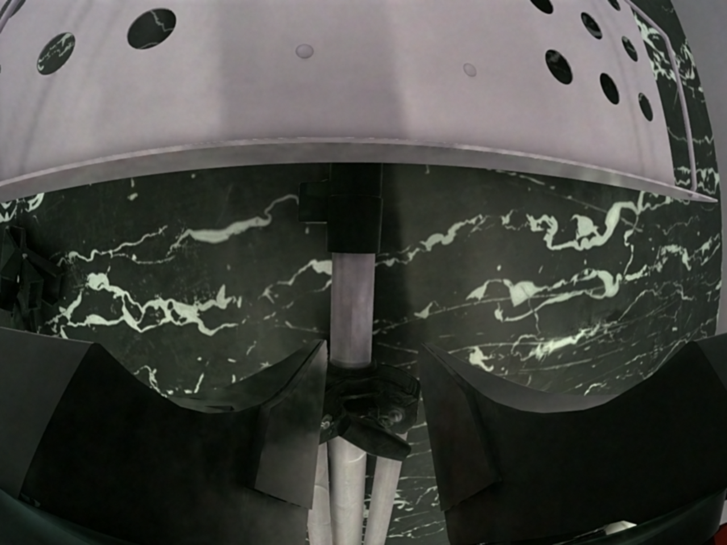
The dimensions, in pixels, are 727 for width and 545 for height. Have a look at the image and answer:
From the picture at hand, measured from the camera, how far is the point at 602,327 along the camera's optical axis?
0.200 metres

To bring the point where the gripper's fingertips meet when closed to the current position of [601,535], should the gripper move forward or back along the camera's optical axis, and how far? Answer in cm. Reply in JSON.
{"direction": "back", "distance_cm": 8.4}

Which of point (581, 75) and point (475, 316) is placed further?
point (475, 316)

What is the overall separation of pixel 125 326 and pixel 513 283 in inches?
9.76

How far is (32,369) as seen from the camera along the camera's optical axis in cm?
1.5

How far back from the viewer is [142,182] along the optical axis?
168 mm

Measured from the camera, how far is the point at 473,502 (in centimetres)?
6.4

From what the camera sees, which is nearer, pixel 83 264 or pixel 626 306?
pixel 83 264

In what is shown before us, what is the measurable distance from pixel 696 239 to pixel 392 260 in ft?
0.904

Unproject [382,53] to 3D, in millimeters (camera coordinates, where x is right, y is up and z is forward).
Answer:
(7, 76, 101)

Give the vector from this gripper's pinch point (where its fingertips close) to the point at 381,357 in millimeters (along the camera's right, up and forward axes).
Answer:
(7, -26, 71)

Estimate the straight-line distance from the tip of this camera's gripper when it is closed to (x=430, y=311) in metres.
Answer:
0.075

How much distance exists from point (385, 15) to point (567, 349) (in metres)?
0.223

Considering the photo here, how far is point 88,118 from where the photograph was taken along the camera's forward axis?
0.078m

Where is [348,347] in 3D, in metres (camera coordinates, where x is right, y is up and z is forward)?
(-0.007, -0.033, 0.146)

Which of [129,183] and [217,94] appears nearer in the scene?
[217,94]

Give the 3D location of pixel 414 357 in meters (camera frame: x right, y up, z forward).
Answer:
(0.030, -0.051, 0.195)

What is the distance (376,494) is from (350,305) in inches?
4.21

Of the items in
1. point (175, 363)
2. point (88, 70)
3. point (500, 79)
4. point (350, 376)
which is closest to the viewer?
point (88, 70)

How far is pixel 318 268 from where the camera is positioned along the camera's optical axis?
7.20 inches

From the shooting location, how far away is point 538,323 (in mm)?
196

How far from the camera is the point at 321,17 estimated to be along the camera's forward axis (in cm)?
9.4

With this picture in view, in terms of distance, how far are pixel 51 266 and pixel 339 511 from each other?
24.4 cm

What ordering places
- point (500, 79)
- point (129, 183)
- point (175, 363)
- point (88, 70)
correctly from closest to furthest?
1. point (88, 70)
2. point (500, 79)
3. point (129, 183)
4. point (175, 363)

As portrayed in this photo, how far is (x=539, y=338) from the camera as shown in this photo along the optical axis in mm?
198

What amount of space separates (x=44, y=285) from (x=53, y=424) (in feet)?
0.857

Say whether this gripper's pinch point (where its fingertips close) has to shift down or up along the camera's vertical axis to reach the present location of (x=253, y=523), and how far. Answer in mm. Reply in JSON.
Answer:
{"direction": "down", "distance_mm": 17}
